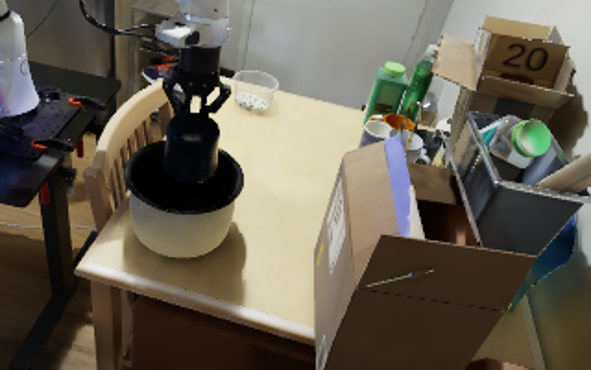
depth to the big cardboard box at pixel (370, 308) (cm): 74.4
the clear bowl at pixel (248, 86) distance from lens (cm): 160.2
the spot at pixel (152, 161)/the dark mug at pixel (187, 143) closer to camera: dark mug at pixel (187, 143)
